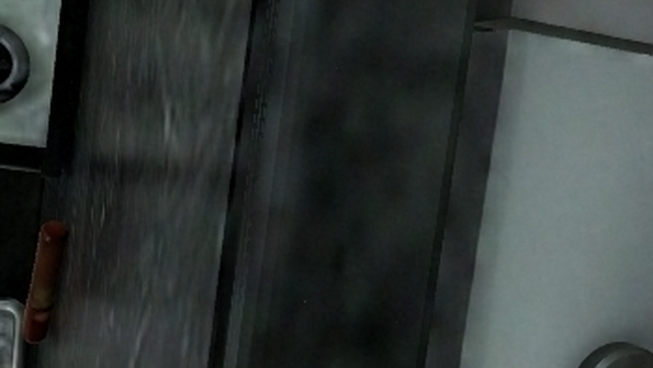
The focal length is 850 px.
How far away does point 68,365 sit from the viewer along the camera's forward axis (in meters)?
0.394

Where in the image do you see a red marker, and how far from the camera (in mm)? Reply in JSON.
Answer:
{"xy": [55, 228], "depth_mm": 450}

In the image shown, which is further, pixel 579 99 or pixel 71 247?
pixel 71 247

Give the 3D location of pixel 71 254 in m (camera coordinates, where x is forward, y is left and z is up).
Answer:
(0.429, 0.130, -0.036)

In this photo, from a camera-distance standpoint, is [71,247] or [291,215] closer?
[291,215]

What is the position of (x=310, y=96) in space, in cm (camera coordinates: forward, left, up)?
(15.4, 0.3, 1.6)

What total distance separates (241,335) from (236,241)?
0.68 inches

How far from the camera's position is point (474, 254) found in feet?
0.593

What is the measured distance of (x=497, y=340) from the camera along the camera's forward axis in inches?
7.26

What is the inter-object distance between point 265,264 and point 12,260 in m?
0.605

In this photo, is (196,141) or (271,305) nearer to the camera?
(271,305)

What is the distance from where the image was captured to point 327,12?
0.153m

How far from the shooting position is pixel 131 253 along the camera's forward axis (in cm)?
25.4

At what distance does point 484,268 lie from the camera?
18.1 centimetres

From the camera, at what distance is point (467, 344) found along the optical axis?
18.2cm

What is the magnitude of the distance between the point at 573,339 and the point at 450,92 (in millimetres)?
67

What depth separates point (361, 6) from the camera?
0.155m

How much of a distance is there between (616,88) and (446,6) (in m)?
0.051
